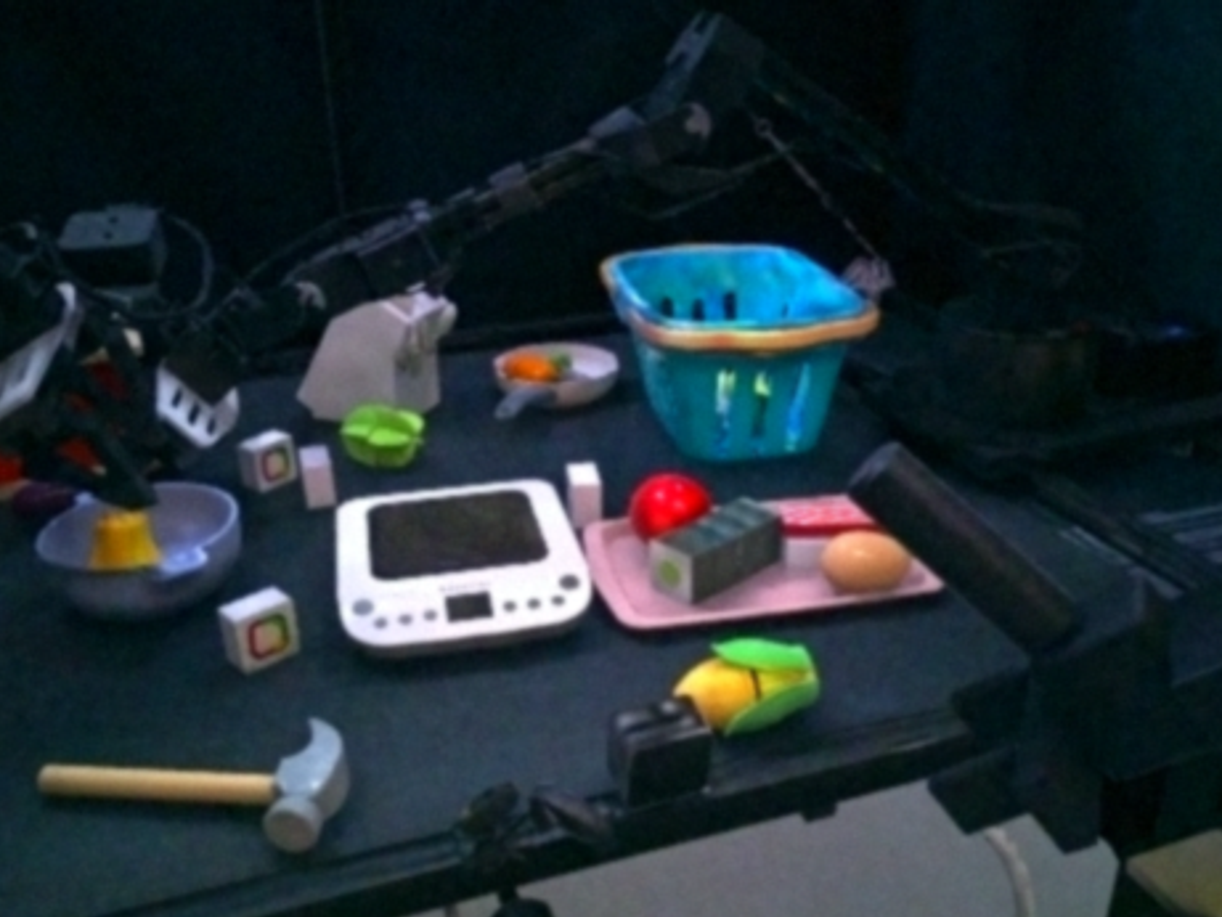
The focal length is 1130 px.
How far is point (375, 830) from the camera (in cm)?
54.9
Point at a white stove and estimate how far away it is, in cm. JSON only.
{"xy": [454, 568], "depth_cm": 71.4}
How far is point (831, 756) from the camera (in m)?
0.596
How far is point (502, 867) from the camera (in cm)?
54.1
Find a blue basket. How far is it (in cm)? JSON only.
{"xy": [693, 417], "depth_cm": 90.7}
